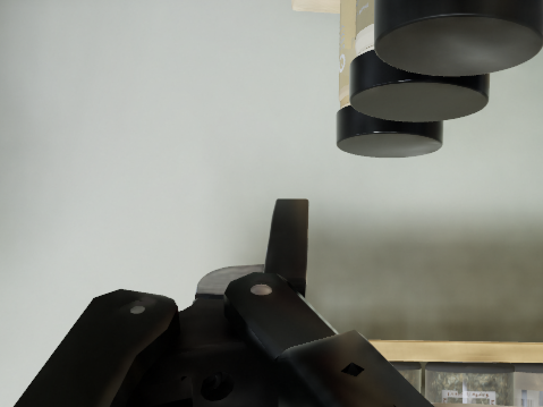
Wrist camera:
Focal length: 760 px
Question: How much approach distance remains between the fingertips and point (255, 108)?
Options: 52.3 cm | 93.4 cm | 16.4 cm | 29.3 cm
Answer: 29.3 cm

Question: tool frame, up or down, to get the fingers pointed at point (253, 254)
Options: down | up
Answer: down

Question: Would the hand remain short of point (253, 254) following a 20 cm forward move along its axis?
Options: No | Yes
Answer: Yes

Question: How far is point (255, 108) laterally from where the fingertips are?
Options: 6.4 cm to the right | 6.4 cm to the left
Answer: 6.4 cm to the left

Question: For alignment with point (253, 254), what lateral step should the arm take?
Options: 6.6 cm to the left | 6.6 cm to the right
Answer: 6.6 cm to the left

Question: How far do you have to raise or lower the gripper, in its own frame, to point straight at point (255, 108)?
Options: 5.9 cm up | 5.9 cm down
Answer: 5.9 cm down

